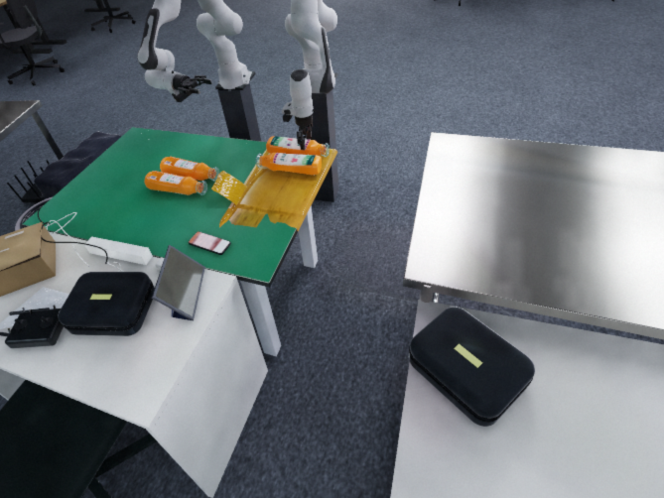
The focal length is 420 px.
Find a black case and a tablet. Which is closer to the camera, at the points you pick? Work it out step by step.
Black case: pixel (450, 341), depth ≈ 110.9 cm
Tablet: pixel (170, 292), depth ≈ 136.3 cm
Compare the depths: 110.9 < 136.3
Closer to the camera: black case
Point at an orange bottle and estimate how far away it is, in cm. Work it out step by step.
Location: (287, 163)
Edges: (262, 162), (321, 165)
Size in the image = √((321 - 262)² + (165 - 162)²) = 59 px
Real size ≈ 26.4 cm
Distance from the camera = focal length · real size / size in the image = 420 · 26.4 / 59 = 187.9 cm
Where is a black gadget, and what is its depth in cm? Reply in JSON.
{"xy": [38, 332], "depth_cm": 136.0}
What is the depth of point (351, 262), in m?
2.371
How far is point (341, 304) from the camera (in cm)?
217.7
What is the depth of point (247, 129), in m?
2.556
